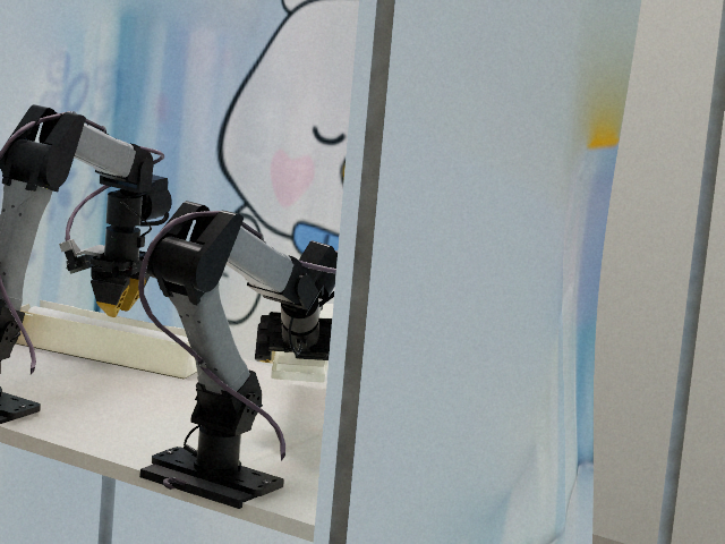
the surface at x=648, y=19 depth: 5.7 metres.
closer: the surface at x=597, y=465 or the white dispenser lid located at x=281, y=365: The white dispenser lid located at x=281, y=365.
range the white dispenser lid located at x=281, y=365 to the surface at x=130, y=354: 0.4 metres.
range to the surface at x=296, y=359: 4.1 metres.
nearer item, the surface at x=130, y=354 vs the surface at x=644, y=260: The surface at x=130, y=354.
the surface at x=693, y=491 depth: 5.9 metres.
